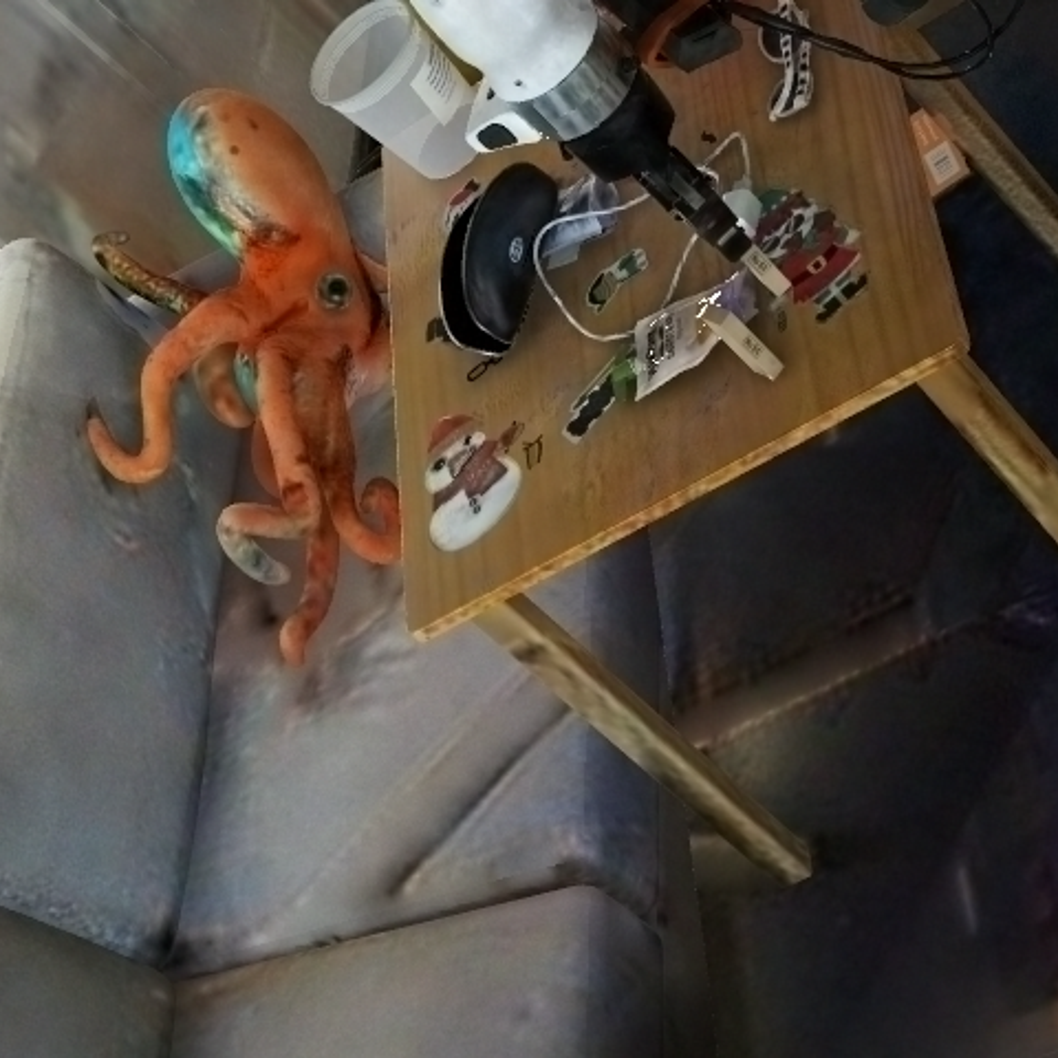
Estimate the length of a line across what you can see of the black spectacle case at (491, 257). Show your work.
True size: about 16.4 cm
Edge pixels: (465, 348), (520, 161)
Size in pixels = sqrt((520 - 465)^2 + (348 - 161)^2) = 195 px
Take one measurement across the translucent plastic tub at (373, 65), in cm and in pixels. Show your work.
True size: about 17.2 cm
Edge pixels: (337, 26), (471, 160)
Size in pixels = sqrt((471 - 337)^2 + (160 - 26)^2) = 190 px
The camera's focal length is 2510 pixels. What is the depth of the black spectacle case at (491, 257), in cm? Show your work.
Depth = focal length * true size / size in pixels = 2510 * 16.4 / 195 = 211.1 cm
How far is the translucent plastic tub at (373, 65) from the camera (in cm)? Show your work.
Depth = focal length * true size / size in pixels = 2510 * 17.2 / 190 = 227.2 cm
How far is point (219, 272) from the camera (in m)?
3.260
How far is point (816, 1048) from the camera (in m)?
2.212
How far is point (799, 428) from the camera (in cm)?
184.1
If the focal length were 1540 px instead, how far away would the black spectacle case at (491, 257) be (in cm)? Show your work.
Depth = focal length * true size / size in pixels = 1540 * 16.4 / 195 = 129.5 cm
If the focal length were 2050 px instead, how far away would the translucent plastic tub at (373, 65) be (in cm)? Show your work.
Depth = focal length * true size / size in pixels = 2050 * 17.2 / 190 = 185.6 cm
